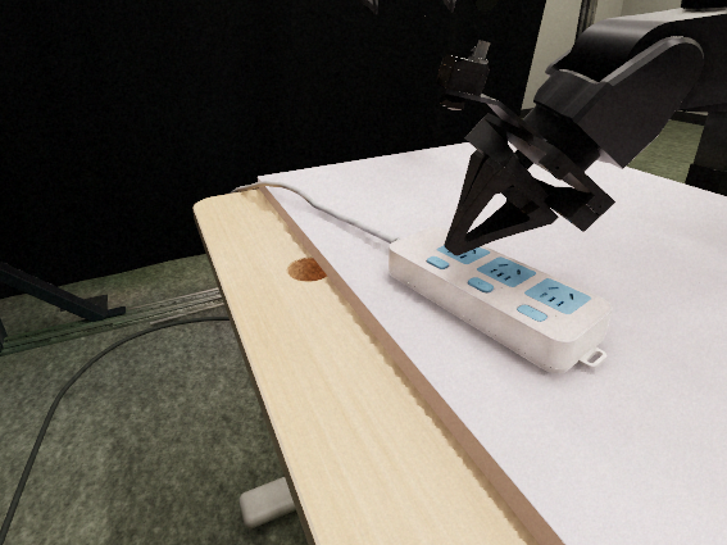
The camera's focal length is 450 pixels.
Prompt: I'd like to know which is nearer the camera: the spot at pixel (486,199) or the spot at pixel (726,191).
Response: spot at pixel (486,199)

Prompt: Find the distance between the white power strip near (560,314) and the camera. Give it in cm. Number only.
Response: 33

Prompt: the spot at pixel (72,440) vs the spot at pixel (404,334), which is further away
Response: spot at pixel (72,440)

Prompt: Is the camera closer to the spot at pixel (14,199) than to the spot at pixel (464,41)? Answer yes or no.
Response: Yes.

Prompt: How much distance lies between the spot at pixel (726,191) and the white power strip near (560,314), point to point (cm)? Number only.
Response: 69

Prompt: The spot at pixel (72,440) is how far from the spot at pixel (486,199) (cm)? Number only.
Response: 110

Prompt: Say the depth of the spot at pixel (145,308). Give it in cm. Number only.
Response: 137

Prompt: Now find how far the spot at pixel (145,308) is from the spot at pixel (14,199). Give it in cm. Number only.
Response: 52

